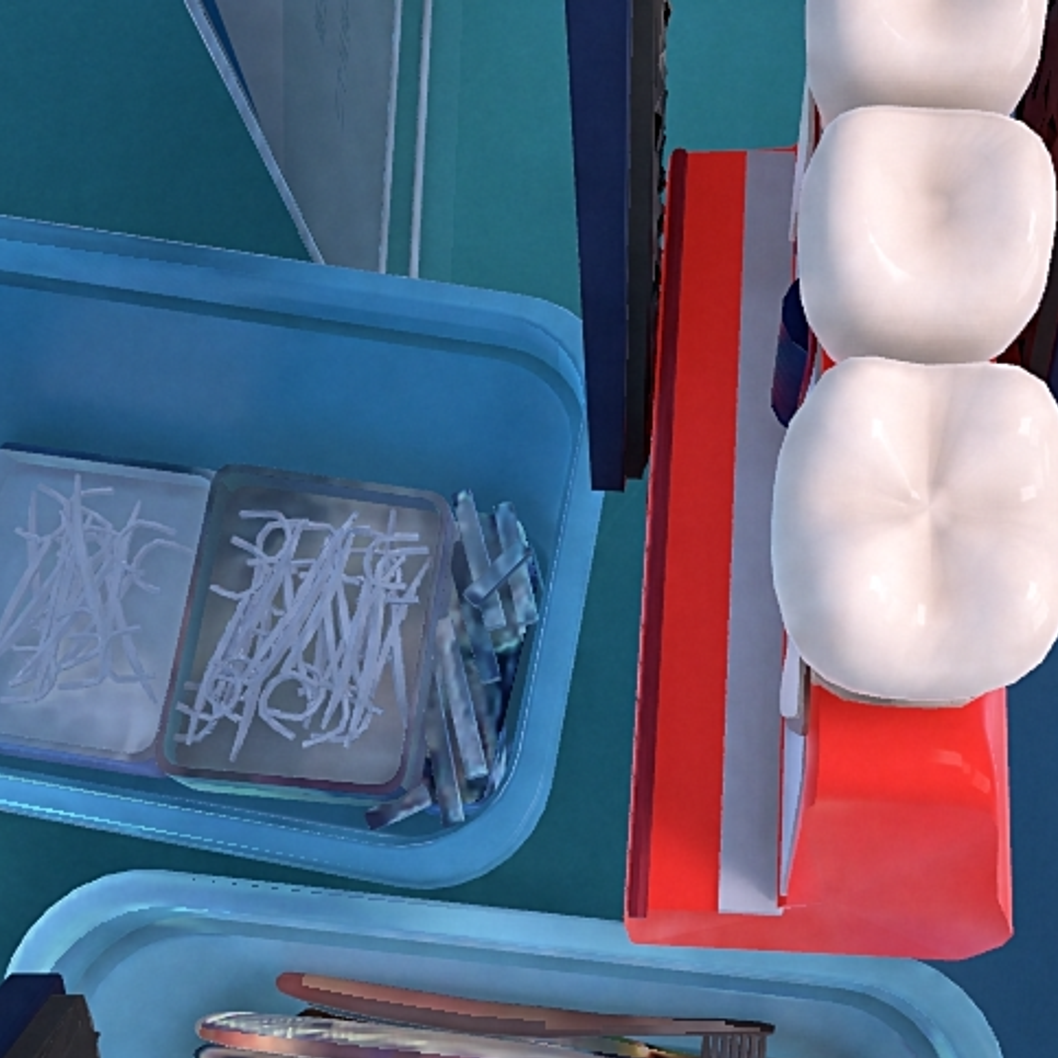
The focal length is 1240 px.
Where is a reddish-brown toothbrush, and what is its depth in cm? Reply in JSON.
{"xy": [351, 999], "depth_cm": 33.7}
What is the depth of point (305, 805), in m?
0.41
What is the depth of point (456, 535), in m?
0.41
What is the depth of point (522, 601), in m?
0.40
